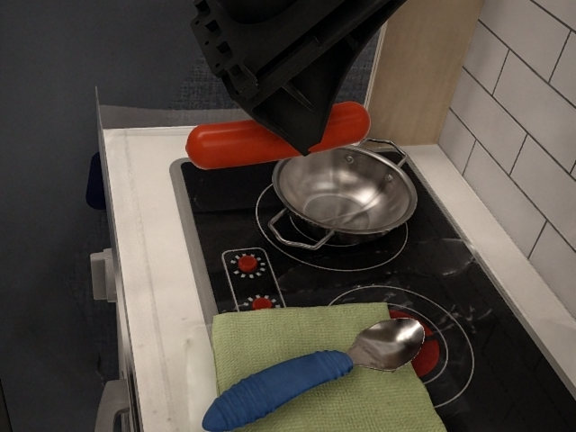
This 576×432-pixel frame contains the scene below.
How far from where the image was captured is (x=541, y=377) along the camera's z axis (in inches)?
14.72

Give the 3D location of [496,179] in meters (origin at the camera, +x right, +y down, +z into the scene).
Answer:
(0.156, -0.027, 0.490)

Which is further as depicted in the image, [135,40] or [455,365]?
[135,40]

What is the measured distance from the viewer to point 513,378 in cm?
37.1

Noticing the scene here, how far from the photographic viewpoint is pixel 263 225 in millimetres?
445

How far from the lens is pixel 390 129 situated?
541 mm

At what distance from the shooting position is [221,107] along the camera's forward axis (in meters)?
0.627

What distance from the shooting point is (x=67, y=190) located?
638mm

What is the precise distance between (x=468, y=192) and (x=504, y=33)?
0.400ft

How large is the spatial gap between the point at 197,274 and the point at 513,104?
9.88 inches

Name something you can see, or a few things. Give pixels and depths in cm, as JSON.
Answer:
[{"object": "hotdog", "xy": [244, 145], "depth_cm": 37.6}, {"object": "silver metal cookware", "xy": [338, 206], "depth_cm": 47.0}, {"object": "spoon", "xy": [265, 394], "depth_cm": 31.9}]

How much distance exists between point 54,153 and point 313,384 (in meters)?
0.389

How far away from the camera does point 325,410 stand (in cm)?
33.0

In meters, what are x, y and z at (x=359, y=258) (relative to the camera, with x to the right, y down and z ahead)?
(0.047, 0.028, 0.432)

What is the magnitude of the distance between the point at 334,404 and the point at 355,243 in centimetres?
12.3

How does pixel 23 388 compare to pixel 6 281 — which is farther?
pixel 23 388

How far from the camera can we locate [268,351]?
0.354m

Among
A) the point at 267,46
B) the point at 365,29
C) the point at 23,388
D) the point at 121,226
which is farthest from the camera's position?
the point at 23,388
